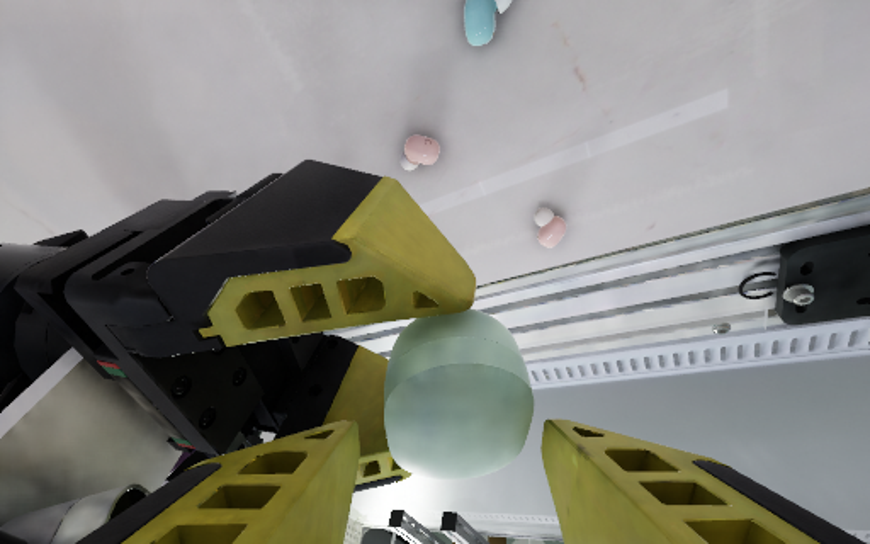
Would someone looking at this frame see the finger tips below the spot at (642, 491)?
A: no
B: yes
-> A
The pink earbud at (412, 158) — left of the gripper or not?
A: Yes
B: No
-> A
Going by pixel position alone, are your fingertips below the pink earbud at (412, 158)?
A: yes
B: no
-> A
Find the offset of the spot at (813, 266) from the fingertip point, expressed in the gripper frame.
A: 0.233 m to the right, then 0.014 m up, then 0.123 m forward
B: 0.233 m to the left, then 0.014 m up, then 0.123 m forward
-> A
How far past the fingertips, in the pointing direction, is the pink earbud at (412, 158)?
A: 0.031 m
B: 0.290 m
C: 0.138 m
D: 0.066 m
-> C
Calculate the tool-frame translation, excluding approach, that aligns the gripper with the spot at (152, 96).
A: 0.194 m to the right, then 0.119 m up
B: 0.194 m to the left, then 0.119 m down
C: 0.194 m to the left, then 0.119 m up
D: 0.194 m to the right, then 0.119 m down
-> C
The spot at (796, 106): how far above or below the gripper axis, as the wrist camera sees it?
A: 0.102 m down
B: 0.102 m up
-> B
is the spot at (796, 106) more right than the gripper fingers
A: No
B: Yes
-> B
